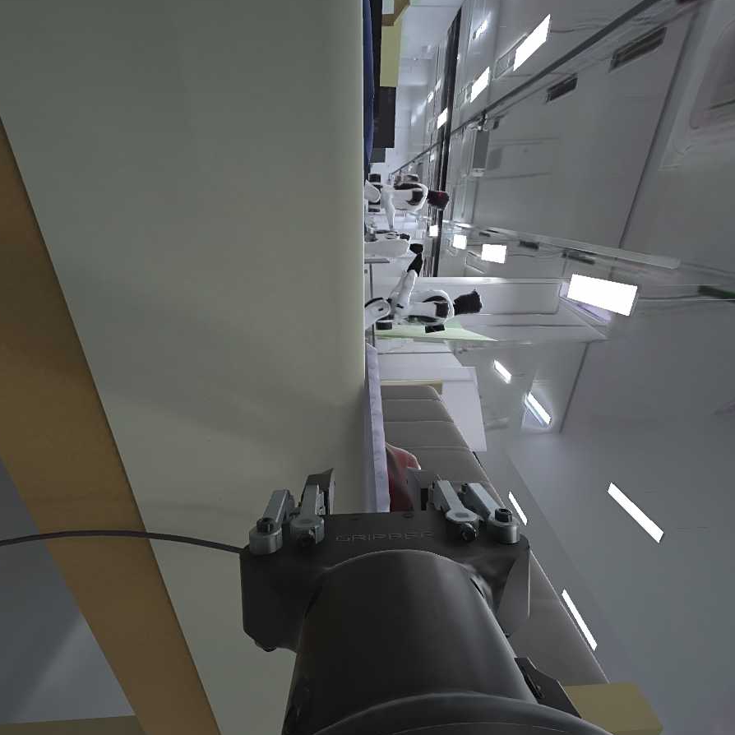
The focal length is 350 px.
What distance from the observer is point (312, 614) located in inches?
3.04

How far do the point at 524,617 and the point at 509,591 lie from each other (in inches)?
0.65

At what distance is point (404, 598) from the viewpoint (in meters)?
0.07

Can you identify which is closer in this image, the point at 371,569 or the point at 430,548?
the point at 371,569

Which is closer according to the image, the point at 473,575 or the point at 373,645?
the point at 373,645

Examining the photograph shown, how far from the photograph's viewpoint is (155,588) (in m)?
0.28

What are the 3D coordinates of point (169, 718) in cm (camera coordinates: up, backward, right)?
(-37.3, -35.3, -20.9)

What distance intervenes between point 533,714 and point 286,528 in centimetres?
10.2

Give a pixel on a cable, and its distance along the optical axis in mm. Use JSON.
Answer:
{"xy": [188, 541], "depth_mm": 227}

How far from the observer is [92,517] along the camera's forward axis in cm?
25.4

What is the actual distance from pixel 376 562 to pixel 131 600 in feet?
1.07

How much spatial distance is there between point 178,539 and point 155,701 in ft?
0.89

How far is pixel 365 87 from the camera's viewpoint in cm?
21.4

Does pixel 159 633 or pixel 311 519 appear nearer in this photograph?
pixel 311 519

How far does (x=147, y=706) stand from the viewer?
1.125ft

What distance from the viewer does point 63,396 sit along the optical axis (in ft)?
0.72

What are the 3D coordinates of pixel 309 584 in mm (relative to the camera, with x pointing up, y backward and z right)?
(-58, -91, -15)

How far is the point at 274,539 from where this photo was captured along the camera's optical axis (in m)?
0.11
